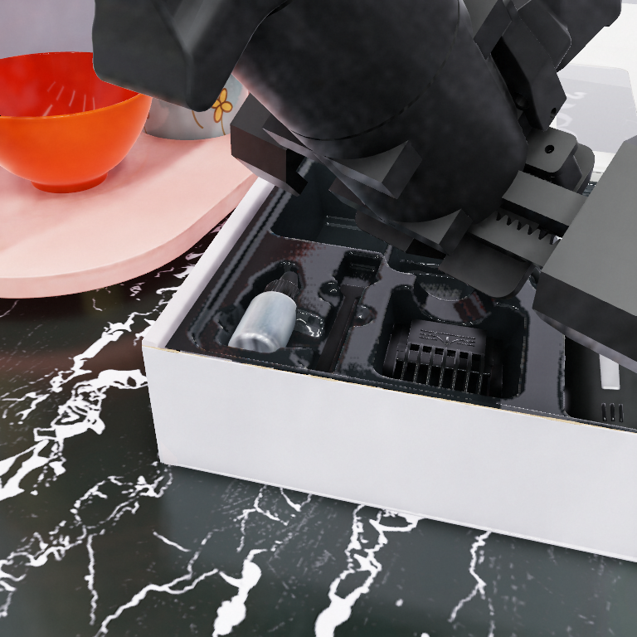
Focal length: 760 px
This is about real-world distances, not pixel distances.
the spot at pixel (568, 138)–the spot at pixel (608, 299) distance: 6.2 centimetres
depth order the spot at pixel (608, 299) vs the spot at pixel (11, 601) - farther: The spot at pixel (11, 601)
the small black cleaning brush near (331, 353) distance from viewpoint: 29.7 centimetres
